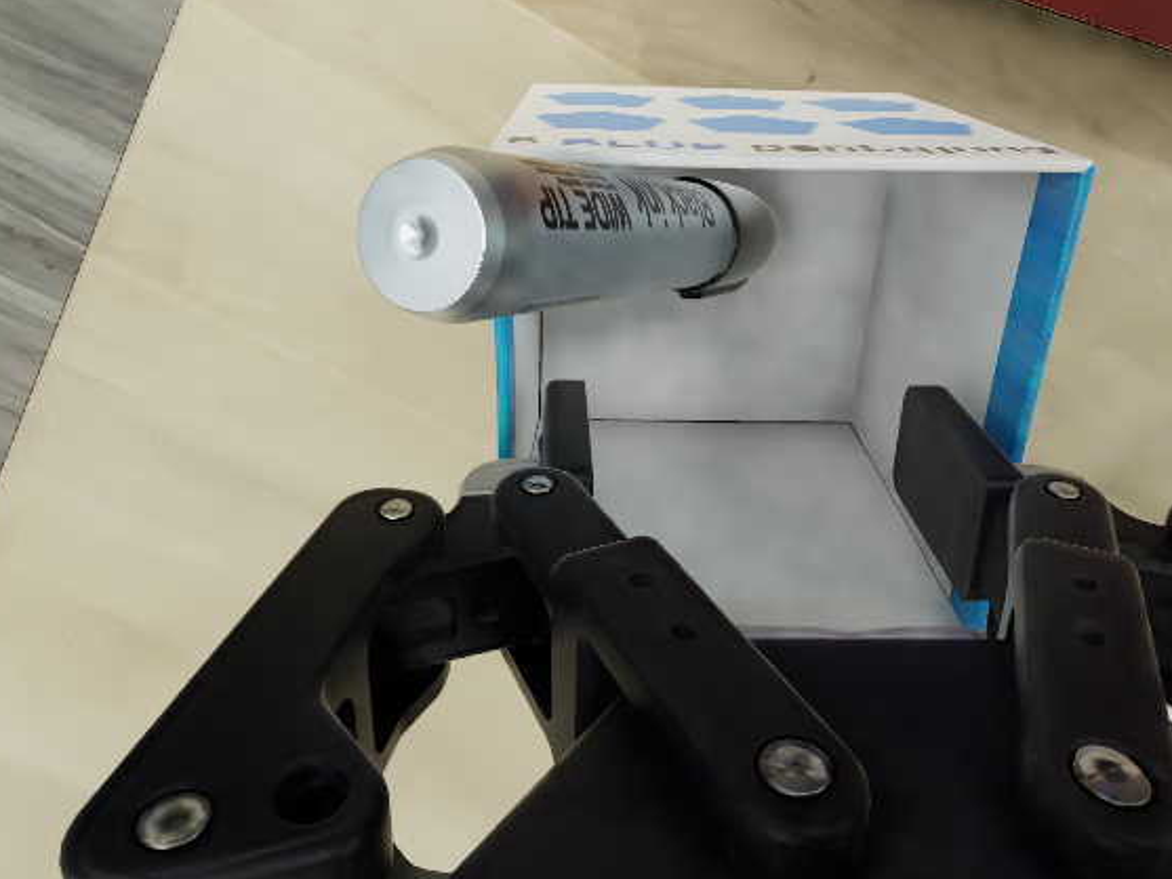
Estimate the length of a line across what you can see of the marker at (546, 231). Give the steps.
True span ≈ 1.9 cm
Edge pixels: (546, 159), (546, 310)
Apparent span = 310 - 159 = 151 px
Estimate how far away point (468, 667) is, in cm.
34.1
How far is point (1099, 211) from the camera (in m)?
0.287
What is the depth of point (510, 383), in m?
0.149
